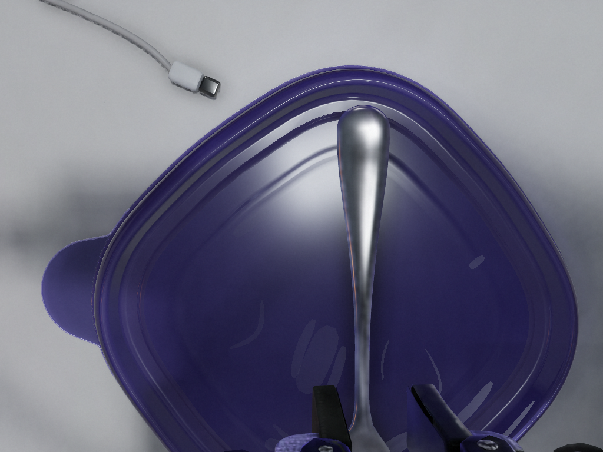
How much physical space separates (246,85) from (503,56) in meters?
0.102

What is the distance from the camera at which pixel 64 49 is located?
0.632ft

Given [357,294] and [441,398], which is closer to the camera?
[441,398]

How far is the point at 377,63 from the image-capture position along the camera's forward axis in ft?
0.650

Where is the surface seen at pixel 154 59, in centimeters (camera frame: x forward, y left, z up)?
(19.4, 5.6, 6.4)

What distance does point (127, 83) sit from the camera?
19.4cm

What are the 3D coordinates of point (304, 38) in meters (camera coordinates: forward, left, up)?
(0.196, -0.001, 0.073)

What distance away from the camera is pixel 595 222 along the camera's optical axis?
20.6 cm

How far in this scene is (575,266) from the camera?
0.677 ft

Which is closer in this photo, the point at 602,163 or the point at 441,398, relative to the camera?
the point at 441,398

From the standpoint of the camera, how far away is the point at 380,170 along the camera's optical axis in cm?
19.4

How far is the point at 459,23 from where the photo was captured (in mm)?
199

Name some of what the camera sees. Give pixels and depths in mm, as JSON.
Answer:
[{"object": "white cable", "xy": [188, 79], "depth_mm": 189}, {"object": "metal fork", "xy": [361, 189], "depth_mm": 195}]

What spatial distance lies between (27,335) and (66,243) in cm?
3.9

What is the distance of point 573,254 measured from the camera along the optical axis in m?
0.206

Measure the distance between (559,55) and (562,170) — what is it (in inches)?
1.80

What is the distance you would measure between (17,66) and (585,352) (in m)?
0.252
